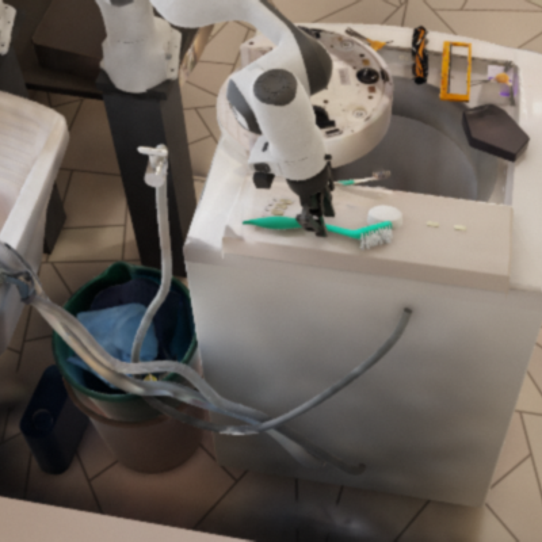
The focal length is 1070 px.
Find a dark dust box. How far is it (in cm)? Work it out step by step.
Location: (507, 141)
Edge pixels: (462, 118), (528, 142)
Apparent span = sqrt((528 - 462)^2 + (142 - 118)^2) = 70 px
Real span: about 13.8 cm
Distance = focal length * real span / apparent span = 1070 * 13.8 / 70 = 210.9 cm
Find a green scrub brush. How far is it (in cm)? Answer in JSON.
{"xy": [386, 232], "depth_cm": 188.1}
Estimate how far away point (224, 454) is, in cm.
266.4
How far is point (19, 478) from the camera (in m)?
2.728
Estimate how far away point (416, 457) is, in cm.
248.7
